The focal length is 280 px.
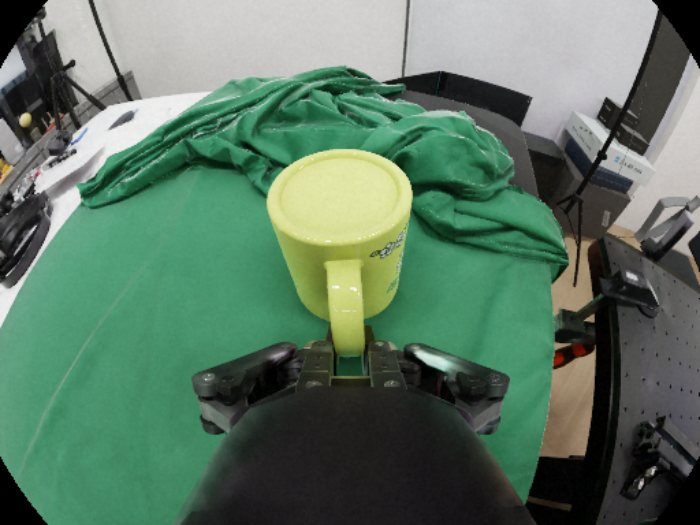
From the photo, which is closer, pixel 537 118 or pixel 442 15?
pixel 442 15

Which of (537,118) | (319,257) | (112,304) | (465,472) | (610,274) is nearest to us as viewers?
(465,472)

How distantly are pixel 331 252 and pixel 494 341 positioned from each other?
0.148 metres

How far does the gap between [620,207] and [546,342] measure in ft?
4.842

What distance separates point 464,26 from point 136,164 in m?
1.268

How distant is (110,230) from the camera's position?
0.890 feet

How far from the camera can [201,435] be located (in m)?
0.155

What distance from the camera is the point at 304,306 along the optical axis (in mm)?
216

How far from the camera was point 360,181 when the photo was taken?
157 millimetres

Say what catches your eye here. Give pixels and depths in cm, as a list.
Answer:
- yellow mug (339, 208): 14.5 cm
- black coiled strip (44, 222): 30.8 cm

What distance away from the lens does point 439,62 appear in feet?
3.173

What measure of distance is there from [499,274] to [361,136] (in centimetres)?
19.4

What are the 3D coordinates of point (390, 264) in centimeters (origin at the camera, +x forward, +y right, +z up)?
(16.1, 2.4, -0.1)

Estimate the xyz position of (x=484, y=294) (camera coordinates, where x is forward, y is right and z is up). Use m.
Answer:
(0.219, 0.117, -0.028)

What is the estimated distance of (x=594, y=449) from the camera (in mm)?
123

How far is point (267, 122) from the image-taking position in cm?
33.7

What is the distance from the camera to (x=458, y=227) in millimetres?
230

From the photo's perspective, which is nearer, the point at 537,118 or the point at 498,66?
the point at 498,66
